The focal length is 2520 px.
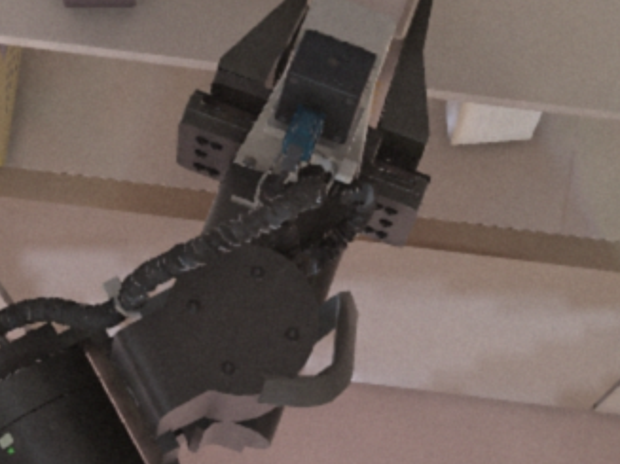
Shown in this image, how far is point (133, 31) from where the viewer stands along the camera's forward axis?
4.318 feet

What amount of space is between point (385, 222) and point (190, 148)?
0.085 m

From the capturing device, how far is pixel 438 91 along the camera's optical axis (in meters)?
1.315

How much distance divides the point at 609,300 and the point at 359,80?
853mm

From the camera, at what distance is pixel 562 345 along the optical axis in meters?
1.981

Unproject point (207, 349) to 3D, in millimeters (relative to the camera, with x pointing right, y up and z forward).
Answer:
(-37, -42, 910)

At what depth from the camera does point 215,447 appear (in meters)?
2.367

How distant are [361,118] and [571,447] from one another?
1456mm

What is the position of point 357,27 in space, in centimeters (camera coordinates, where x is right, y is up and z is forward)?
(1.8, 7.7, 94.0)

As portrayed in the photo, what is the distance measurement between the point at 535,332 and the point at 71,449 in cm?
100.1

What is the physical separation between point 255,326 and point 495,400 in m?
1.483

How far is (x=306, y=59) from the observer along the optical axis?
92.6 cm

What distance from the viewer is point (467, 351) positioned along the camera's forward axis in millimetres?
2074

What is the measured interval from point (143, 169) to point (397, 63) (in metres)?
0.645

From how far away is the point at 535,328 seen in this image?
1913mm

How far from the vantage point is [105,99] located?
1.658 meters

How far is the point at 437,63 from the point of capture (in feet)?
4.313

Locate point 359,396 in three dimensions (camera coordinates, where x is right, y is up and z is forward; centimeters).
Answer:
(4.7, -15.6, 237.8)
